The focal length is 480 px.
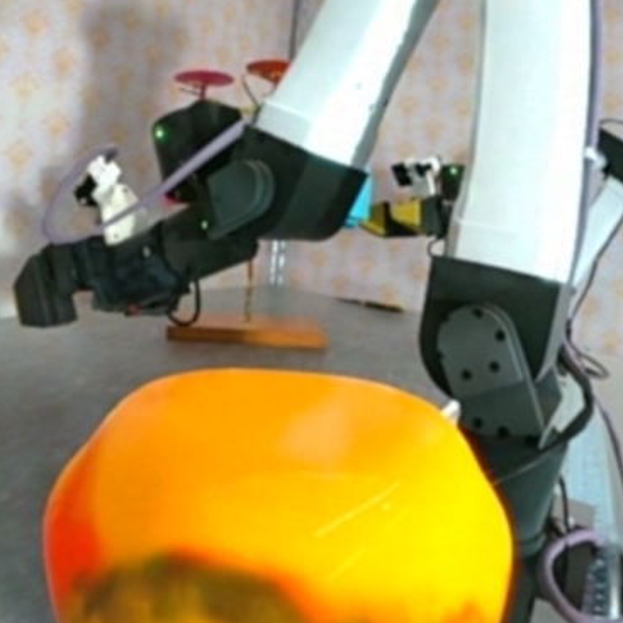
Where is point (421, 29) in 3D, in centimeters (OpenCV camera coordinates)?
(6.7, -17.7, 26.2)

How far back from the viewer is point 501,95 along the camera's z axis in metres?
0.205

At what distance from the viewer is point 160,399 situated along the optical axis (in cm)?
8.2

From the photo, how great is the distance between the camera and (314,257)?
1352 mm

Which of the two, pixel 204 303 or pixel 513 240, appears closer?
pixel 513 240

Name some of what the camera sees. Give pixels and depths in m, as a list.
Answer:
- wine glass rack (272, 326): 0.658 m

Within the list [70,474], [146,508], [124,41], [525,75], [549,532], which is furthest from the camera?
[124,41]

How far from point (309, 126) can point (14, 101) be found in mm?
697

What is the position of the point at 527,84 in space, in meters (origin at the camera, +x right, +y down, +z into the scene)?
(0.099, -0.111, 0.197)

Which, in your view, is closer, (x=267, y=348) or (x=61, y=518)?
(x=61, y=518)

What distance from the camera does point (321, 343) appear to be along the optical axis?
63.9 centimetres

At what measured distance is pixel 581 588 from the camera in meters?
0.195

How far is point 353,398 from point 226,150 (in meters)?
0.273

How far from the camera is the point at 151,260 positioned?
34.0 cm

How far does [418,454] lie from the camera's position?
7.1cm

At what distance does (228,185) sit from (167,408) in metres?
0.219

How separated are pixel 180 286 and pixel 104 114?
0.678 meters

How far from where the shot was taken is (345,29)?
0.816ft
